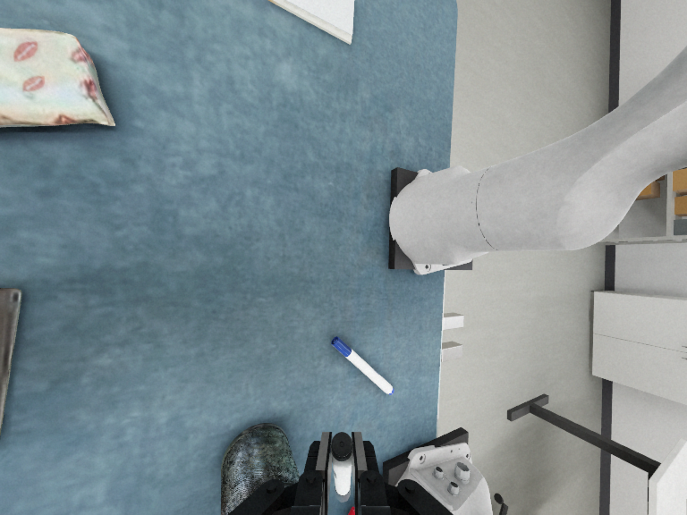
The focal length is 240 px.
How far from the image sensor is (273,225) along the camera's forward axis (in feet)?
1.04

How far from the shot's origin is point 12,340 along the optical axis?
8.33 inches

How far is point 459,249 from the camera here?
0.33m

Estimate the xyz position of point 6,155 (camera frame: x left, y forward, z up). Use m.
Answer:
(0.302, 0.211, 0.092)

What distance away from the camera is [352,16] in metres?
0.36

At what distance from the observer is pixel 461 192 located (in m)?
0.29

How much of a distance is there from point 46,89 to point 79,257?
14.7 cm

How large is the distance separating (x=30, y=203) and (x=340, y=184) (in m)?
0.33

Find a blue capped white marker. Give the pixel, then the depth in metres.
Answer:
(381,384), 0.383 metres

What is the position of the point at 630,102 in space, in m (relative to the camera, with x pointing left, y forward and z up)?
(-0.219, 0.180, 0.119)

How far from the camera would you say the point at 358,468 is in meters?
0.13

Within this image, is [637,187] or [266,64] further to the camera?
[266,64]

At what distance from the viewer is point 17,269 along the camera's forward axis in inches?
8.45

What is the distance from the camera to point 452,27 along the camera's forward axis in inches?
18.86

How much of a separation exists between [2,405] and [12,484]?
0.07m

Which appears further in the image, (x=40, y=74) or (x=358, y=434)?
(x=40, y=74)

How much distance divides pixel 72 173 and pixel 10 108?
0.06 m

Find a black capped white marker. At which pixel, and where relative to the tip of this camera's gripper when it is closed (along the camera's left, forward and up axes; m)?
(338, 450), offset (0.002, -0.011, 0.012)
